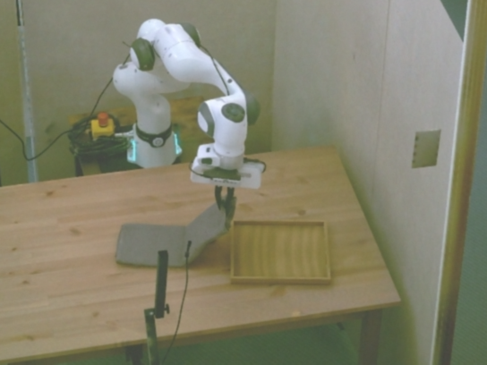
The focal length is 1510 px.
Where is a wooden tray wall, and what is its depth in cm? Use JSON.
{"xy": [256, 222], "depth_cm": 457.8}
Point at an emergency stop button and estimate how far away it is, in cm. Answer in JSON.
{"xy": [104, 126], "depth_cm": 512.1}
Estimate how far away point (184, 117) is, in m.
5.28
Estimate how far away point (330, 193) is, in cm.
471.3
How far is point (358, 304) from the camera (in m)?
4.33
